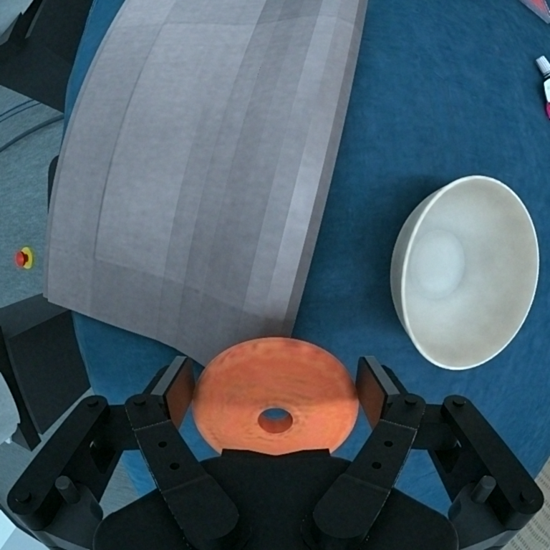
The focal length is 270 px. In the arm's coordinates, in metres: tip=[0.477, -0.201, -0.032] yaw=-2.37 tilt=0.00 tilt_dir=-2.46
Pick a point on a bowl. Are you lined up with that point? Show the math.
Bowl: pixel (471, 273)
Where the gripper would land: (275, 349)
Gap right in the image ≈ 0.153 m
Gap up in the image ≈ 0.042 m
Image right, in the arm's axes = (cos(yaw), sin(yaw)) = (cos(-2.37), sin(-2.37)) = (-0.717, -0.697)
Image up, in the arm's axes = (-sin(yaw), cos(yaw)) = (0.697, -0.717)
Move = gap right × image right + gap up × image up = 0.153 × (-0.717, -0.697) + 0.042 × (0.697, -0.717) = (-0.080, -0.137) m
Target = tip + move = (0.477, -0.201) + (-0.080, -0.137) = (0.397, -0.338) m
Length of the move = √((-0.080)² + (-0.137)²) = 0.159 m
Lined up (within 0.02 m)? 0.159 ≥ 0.02, so no
